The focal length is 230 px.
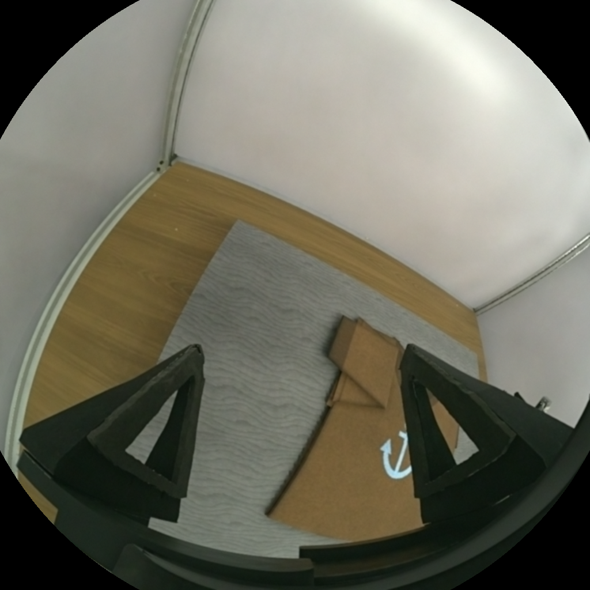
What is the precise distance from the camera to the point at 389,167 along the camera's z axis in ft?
1.348

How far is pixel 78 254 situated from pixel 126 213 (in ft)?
0.394

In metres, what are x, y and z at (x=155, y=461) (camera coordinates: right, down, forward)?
(-0.055, 0.067, 0.063)

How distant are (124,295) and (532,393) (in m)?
1.094

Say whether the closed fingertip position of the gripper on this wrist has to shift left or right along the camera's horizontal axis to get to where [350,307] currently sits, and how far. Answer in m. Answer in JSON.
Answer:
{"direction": "right", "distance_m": 0.072}

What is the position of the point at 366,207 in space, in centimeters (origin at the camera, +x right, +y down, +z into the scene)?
(17.4, -21.3, 51.2)

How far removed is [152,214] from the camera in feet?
1.088

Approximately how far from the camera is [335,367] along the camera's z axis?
25.6 cm

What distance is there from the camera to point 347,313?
30.2 cm

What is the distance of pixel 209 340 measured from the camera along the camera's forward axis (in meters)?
0.211

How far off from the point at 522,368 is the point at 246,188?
102.9 centimetres

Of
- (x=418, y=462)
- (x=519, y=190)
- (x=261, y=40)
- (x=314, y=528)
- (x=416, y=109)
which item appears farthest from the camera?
(x=519, y=190)

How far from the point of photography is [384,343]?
289 mm

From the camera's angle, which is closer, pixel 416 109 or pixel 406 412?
pixel 406 412

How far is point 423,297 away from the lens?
1.861 ft

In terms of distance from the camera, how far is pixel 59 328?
190mm

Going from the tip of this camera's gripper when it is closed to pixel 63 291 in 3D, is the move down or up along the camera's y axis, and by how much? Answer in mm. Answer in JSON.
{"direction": "up", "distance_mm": 32}

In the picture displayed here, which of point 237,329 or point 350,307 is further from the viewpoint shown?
point 350,307

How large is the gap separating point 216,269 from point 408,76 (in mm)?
460

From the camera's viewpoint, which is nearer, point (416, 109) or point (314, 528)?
point (314, 528)

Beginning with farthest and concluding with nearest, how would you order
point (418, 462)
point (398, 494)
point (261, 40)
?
point (261, 40)
point (398, 494)
point (418, 462)

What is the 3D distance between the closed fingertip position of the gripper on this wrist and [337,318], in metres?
0.203

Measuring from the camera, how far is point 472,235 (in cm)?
49.3

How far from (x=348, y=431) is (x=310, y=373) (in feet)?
0.259

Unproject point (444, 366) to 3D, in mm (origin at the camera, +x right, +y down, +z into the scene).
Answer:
(52, 25, 66)

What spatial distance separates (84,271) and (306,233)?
416 millimetres

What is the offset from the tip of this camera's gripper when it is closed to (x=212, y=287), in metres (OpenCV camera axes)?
(-0.092, -0.036, 0.142)
